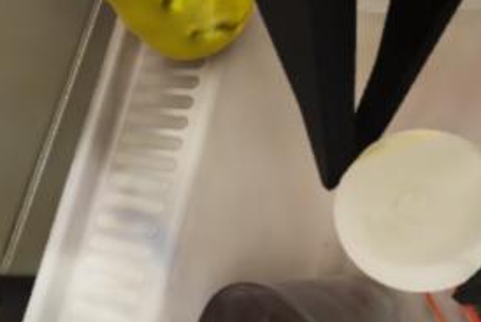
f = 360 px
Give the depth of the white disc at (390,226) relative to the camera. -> 9.7 centimeters
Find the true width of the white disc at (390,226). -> 4.2 centimeters
